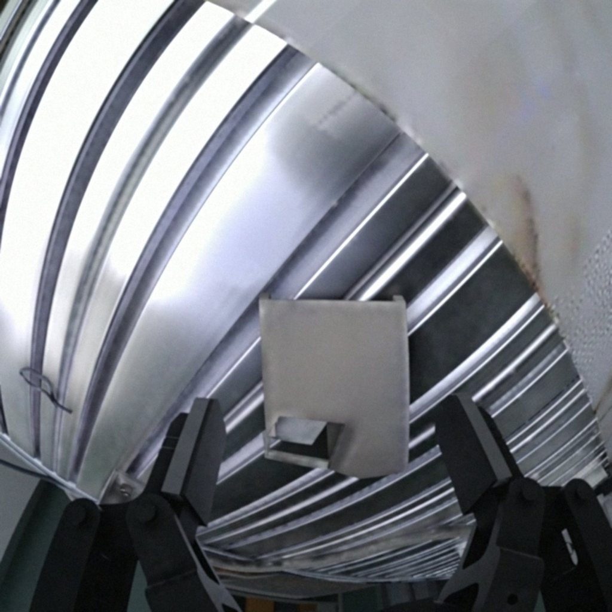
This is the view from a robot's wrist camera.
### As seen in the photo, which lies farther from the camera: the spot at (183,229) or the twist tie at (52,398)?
The twist tie at (52,398).

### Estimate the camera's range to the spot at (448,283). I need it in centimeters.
About 10.4cm.

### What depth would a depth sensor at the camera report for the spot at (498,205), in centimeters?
About 8.0cm.

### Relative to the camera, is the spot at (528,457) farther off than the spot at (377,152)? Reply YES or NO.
YES.

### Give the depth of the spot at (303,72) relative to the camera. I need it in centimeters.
About 7.4cm.

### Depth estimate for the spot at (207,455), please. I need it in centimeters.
About 7.8cm.

